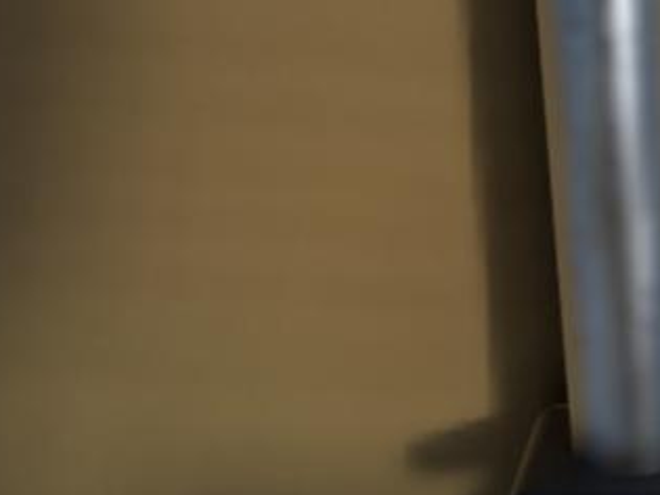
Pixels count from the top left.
Operator: I'm checking: the silver honing rod at (614, 475) further than 240 millimetres from the camera?
Robot: Nope.
Operator: I'm checking: the surface at (539, 416) further than 70 millimetres from the camera?
Robot: Yep.
Operator: I'm checking: the surface at (631, 143) further than 200 millimetres from the camera?
Robot: Nope.
Operator: I'm checking: the surface at (560, 479) further than 81 millimetres from the camera?
Robot: Yep.
